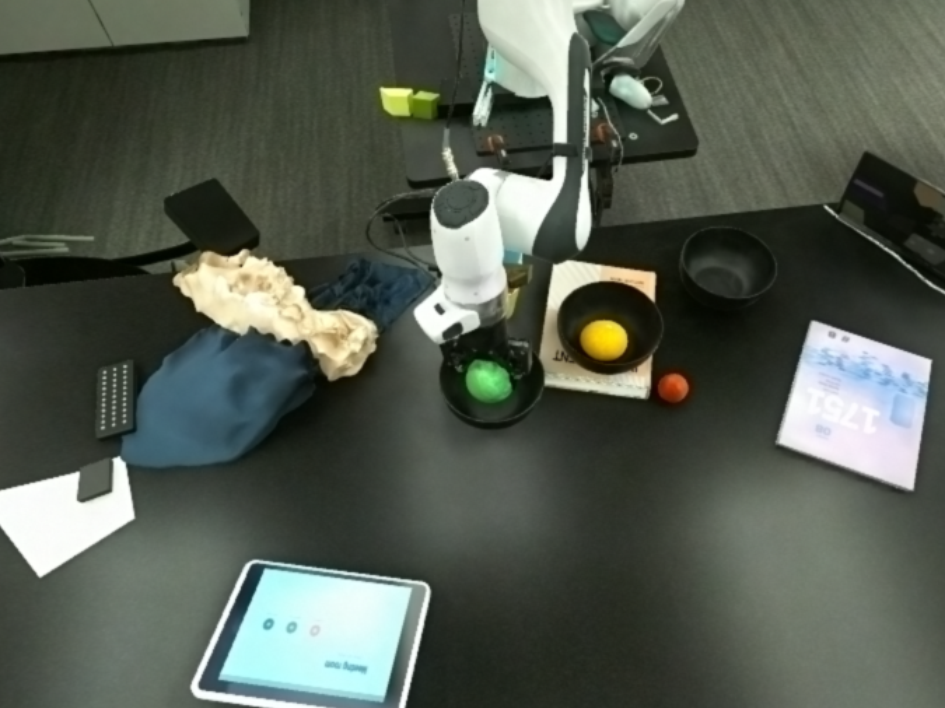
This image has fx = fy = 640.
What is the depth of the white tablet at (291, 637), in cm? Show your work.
True span ~ 26.5 cm
Opposite edges: (217, 627), (417, 654)
Apparent span = sqrt((417 - 217)**2 + (654 - 627)**2) = 202 px
Distance = focal length * true span / apparent span = 640 * 26.5 / 202 = 84.0 cm
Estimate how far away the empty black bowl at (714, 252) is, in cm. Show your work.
True span ~ 17.7 cm
Opposite edges: (679, 268), (776, 268)
Apparent span = 776 - 679 = 97 px
Distance = focal length * true span / apparent span = 640 * 17.7 / 97 = 116.8 cm
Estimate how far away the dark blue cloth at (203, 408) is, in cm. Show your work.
True span ~ 29.4 cm
Opposite edges: (139, 467), (277, 341)
Apparent span = sqrt((277 - 139)**2 + (467 - 341)**2) = 187 px
Distance = focal length * true span / apparent span = 640 * 29.4 / 187 = 100.6 cm
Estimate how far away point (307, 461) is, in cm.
101.2
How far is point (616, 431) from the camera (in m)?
1.051
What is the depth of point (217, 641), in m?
0.822
